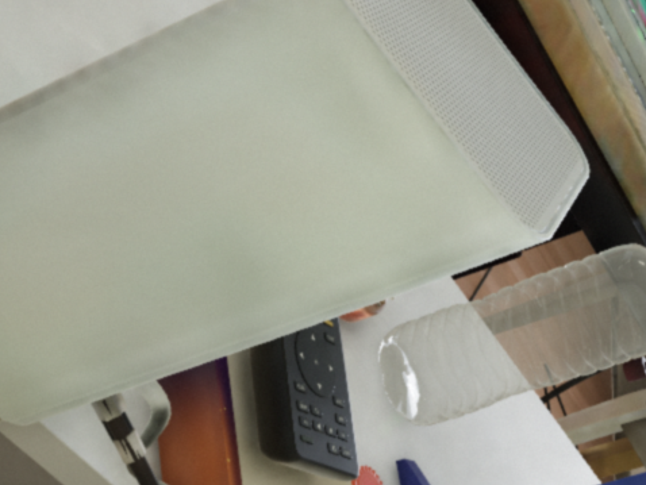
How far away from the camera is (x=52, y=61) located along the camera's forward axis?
56.5 centimetres

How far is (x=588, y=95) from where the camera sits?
1.043 m

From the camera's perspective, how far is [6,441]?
1.638ft

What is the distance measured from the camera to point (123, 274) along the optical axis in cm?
40.2

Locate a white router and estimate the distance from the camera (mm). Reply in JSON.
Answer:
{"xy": [219, 137], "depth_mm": 375}

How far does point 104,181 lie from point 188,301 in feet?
0.148

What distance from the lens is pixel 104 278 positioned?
40.5 cm

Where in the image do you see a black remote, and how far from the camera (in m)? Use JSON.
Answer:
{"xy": [296, 420], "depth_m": 0.528}

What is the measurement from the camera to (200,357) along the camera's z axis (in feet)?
1.342

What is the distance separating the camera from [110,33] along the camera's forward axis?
613 millimetres

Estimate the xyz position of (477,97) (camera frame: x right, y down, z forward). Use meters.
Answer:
(0.048, -0.045, 0.391)

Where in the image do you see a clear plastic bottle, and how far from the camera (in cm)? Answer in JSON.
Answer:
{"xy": [566, 337], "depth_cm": 67.0}

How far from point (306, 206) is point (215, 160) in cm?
3.1

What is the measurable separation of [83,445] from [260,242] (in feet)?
0.507

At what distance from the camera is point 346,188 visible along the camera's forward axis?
14.44 inches

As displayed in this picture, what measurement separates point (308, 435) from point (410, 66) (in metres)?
0.219

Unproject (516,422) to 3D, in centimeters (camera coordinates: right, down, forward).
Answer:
(14.2, 13.1, 89.7)
